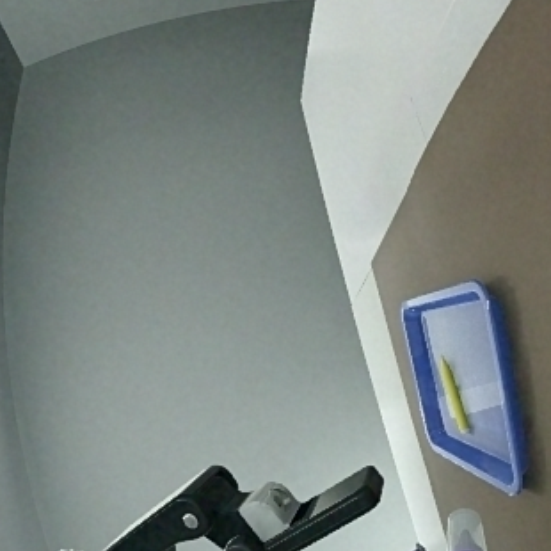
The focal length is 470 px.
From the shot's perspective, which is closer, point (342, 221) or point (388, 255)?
point (388, 255)

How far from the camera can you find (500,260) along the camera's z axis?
48.0 cm

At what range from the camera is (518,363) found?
46.7 centimetres

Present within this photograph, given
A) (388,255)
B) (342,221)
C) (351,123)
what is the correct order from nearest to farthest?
(388,255) → (351,123) → (342,221)

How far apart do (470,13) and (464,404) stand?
0.54 meters

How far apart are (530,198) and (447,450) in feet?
1.47

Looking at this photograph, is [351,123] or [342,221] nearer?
[351,123]

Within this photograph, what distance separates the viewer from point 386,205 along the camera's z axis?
890 mm

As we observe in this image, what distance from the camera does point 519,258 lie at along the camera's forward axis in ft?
1.44

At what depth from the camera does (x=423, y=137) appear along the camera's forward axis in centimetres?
66.2

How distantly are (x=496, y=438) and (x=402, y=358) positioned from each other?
40.1 centimetres

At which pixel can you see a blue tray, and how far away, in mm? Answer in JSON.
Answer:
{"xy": [438, 320], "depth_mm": 691}

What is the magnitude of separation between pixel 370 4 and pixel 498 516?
3.001 feet

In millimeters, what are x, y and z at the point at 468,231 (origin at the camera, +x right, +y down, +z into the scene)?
(229, -61, 550)

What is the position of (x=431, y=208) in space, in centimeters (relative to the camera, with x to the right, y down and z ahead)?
(21.5, -10.2, 65.8)

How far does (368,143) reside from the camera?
37.02 inches

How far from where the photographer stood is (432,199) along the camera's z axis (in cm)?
64.6

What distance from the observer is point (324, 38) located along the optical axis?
1187 mm
